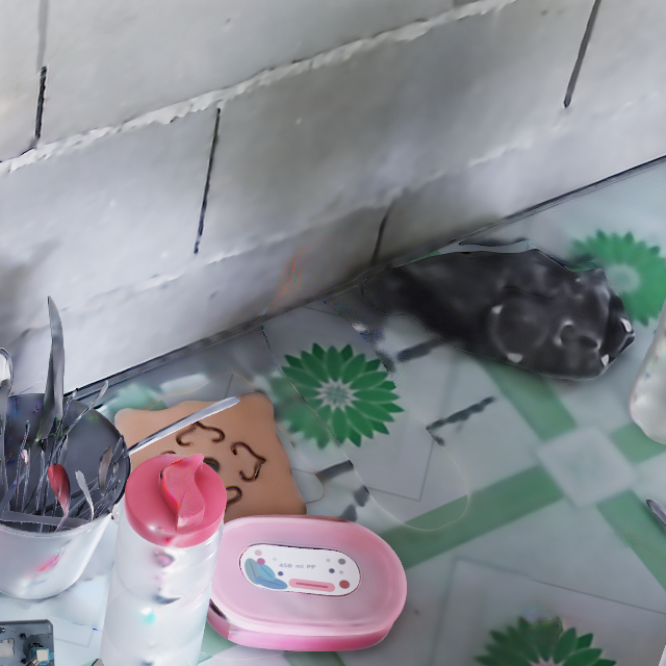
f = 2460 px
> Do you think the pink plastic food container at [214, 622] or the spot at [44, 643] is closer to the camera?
spot at [44, 643]
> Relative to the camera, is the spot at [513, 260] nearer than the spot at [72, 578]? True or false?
false
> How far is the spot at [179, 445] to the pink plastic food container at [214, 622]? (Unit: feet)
0.6
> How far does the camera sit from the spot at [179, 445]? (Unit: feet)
7.0
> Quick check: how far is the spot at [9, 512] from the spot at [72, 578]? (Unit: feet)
0.3
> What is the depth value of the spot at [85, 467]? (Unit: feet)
6.7
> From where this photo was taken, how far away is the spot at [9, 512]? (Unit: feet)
6.7
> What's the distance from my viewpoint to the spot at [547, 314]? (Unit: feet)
7.5
